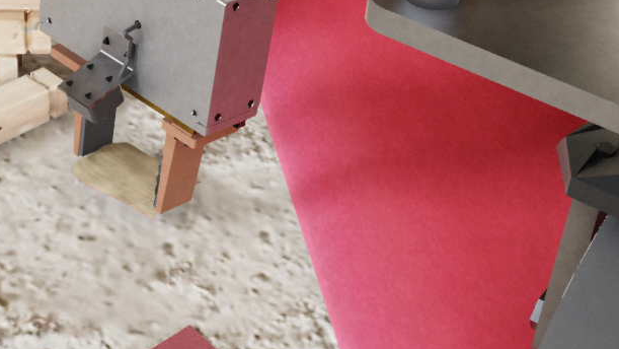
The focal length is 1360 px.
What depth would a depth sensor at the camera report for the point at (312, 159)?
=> Depth: 0.895 m.
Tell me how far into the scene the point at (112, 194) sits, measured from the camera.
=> 0.830 m.
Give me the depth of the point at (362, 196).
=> Approximately 0.868 m.
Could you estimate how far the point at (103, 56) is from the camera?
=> I'd say 0.779 m.
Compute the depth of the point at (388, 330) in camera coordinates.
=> 0.773 m or so.
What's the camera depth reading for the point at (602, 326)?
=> It's 0.527 m away.
